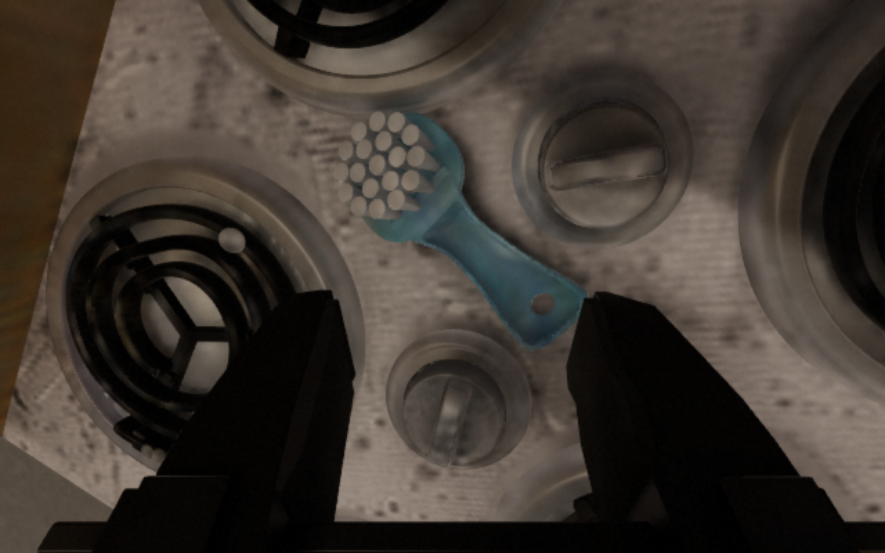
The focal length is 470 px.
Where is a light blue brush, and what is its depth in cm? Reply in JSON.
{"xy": [394, 190], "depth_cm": 13.3}
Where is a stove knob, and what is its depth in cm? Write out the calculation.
Position in the image: (592, 179)
Edge pixels: (561, 123), (648, 210)
Span in the image = sqrt((648 - 561)**2 + (210 - 123)**2) = 123 px
Physical span ~ 3.5 cm
Distance = focal length * physical span / span in the image = 470 * 3.5 / 123 = 13.4 cm
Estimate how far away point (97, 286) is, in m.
0.17
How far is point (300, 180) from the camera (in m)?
0.17
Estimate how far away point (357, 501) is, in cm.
19.2
